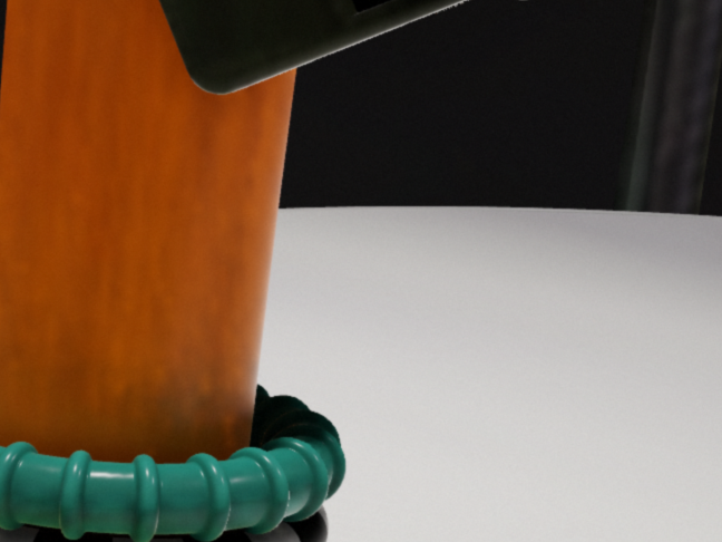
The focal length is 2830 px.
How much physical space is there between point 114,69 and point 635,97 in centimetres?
120.6

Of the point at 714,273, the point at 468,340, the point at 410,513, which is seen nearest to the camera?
the point at 410,513

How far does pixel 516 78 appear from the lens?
150.6 cm

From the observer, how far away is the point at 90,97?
357 mm

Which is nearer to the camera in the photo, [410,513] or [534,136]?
[410,513]

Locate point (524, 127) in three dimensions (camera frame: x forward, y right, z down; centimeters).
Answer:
(151.1, 8.7, -7.6)

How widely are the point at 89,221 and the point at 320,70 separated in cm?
115.6

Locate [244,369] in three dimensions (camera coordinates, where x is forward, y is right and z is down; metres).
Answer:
(0.374, -0.015, 0.013)

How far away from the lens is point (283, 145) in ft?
1.223

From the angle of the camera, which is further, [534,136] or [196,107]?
[534,136]

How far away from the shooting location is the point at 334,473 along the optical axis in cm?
38.1

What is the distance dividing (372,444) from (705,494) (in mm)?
81

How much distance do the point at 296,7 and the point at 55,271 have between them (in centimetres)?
6.6

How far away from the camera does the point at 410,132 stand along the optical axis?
1515mm

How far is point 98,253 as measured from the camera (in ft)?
1.182

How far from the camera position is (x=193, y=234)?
36.2 cm

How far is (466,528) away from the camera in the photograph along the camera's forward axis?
24.95 inches

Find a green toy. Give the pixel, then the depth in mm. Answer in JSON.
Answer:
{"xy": [264, 472], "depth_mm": 365}
